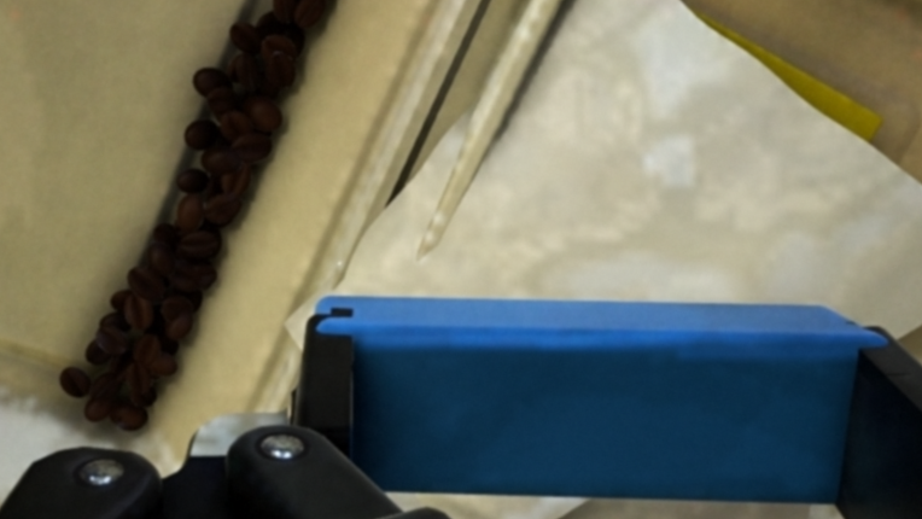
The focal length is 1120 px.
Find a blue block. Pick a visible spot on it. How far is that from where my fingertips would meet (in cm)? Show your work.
Where the fingertips would meet: at (571, 364), depth ≈ 16.8 cm
Blue block: at (521, 380), depth ≈ 15.0 cm
Forward = object depth − fingertip depth = 15.0 − 16.8 = -1.8 cm
Right of the fingertips ≈ -1.1 cm
Down from the fingertips ≈ 0.2 cm
Total distance = √(forward² + right² + down²) = √((-1.8)² + (-1.1)² + 0.2²) = 2.1 cm
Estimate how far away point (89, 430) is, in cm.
32.9
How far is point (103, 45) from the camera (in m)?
0.29
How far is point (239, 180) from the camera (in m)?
0.30
